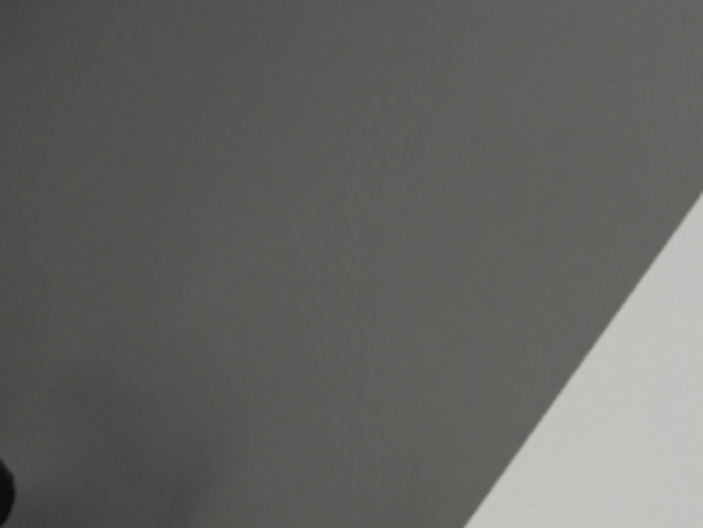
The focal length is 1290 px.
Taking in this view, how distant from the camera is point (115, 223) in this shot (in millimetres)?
2138

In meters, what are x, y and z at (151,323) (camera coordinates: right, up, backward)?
(-0.282, -0.089, -1.956)

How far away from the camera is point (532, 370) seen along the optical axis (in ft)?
5.20

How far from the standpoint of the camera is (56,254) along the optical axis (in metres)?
2.15

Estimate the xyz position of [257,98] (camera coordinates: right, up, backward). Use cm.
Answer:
(-14.4, 26.4, -217.8)

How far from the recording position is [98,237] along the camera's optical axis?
7.005ft

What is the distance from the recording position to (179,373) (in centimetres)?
186.6

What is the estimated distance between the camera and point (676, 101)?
69.11 inches

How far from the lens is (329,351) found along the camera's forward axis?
176.3 centimetres

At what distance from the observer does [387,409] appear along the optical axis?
165.4cm

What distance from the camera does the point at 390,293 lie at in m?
1.78
